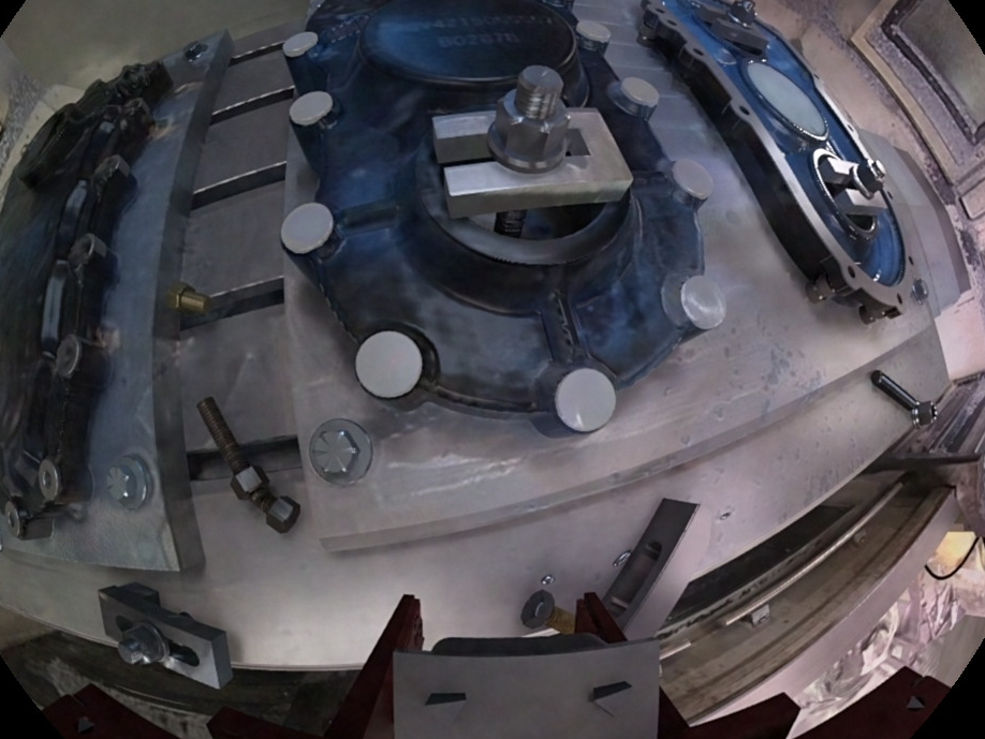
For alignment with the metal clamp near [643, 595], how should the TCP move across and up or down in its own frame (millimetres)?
73 mm to the right / 25 mm down
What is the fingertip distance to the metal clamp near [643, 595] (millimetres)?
93 mm
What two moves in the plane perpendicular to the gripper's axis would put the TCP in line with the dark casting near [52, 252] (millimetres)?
294 mm to the left / 159 mm up
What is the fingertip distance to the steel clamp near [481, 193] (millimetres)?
150 mm
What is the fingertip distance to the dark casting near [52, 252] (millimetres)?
335 mm
